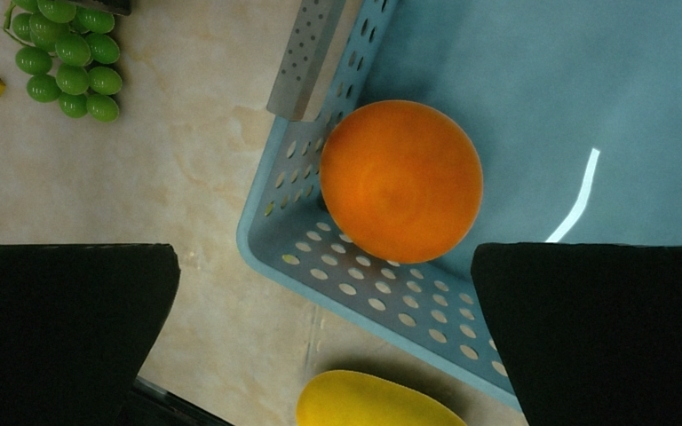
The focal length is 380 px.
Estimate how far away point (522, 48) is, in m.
0.194
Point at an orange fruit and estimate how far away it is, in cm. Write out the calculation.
Location: (386, 188)
Edge pixels: (319, 181), (482, 181)
Span in the image = 482 - 319 = 163 px
Actual span ≈ 7.7 cm
Distance = focal length * actual span / span in the image = 380 * 7.7 / 163 = 18.0 cm
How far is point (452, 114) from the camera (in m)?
0.210
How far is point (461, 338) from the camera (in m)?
0.173
